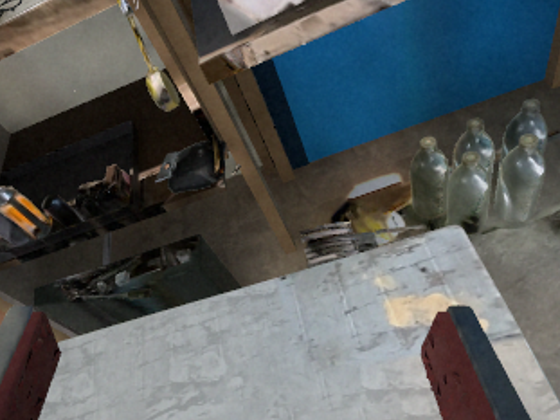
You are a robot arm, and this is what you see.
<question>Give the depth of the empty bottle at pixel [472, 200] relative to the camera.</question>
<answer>41.4 in</answer>
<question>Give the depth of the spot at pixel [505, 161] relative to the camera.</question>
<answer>41.3 in</answer>
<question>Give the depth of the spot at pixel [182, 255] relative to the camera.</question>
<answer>38.4 in</answer>
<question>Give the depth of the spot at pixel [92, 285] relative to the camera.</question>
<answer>39.2 in</answer>
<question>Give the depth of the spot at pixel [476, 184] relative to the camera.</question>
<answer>40.3 in</answer>
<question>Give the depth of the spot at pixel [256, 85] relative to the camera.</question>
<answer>45.0 in</answer>
